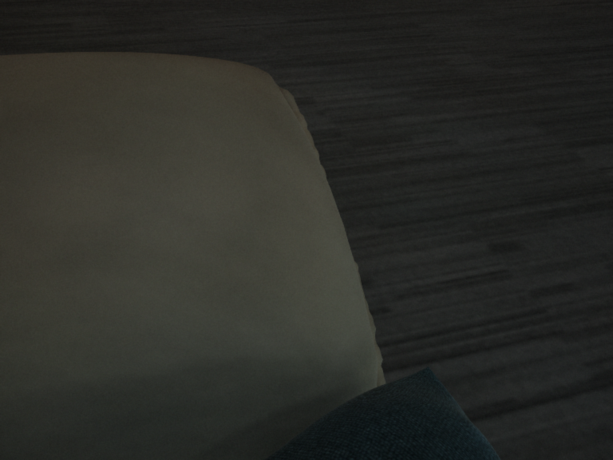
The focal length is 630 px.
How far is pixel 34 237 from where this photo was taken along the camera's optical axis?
24.2 cm

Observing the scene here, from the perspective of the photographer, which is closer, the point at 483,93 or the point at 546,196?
the point at 546,196

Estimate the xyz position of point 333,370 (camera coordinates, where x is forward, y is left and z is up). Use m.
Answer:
(0.276, -0.012, -0.061)

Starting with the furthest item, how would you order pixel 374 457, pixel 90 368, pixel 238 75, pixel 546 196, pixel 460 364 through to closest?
pixel 546 196 > pixel 460 364 > pixel 238 75 > pixel 90 368 > pixel 374 457

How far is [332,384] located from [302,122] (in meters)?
0.20

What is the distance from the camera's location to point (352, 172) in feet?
4.41

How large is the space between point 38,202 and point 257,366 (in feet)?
0.36

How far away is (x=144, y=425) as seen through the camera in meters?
0.24

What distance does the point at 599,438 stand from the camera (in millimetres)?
790

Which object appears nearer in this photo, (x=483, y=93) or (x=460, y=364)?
(x=460, y=364)

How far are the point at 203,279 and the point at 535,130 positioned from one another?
57.03 inches

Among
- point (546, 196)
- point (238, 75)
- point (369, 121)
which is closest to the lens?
point (238, 75)

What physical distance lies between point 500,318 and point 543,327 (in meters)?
0.06

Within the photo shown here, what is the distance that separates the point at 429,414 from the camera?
0.21 meters

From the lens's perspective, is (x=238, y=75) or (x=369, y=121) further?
(x=369, y=121)

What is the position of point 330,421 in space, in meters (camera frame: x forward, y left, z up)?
(0.215, -0.008, -0.065)

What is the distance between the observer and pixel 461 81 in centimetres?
181.0

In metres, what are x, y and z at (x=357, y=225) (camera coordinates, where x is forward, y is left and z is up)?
(1.174, -0.094, 0.008)

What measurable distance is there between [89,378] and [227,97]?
16.7cm

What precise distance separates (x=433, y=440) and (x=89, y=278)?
0.454ft

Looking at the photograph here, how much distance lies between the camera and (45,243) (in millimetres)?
242

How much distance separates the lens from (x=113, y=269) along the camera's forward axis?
0.801ft

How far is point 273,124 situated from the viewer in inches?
13.36
